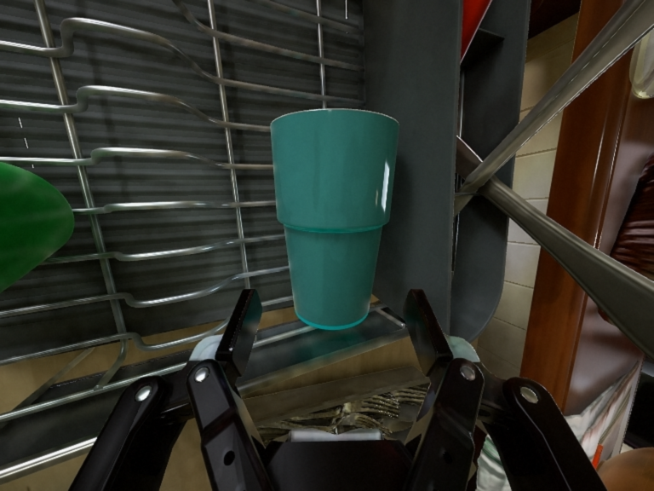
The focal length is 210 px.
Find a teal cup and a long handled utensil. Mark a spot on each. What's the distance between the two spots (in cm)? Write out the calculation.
Teal cup: pixel (327, 162), depth ≈ 11.0 cm
Long handled utensil: pixel (634, 315), depth ≈ 8.8 cm
Gap across the image ≈ 15.0 cm
Depth gap = 11.0 − 8.8 = 2.2 cm
Total distance = √(gap across the image² + depth gap²) = √(15.0² + 2.2²) = 15.2 cm
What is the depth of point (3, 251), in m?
0.08
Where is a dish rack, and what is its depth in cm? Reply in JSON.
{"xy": [43, 443], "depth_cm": 10.2}
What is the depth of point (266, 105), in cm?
18.6
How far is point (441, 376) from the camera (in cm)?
8.5
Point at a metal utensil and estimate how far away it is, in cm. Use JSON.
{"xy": [625, 30], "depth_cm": 7.9}
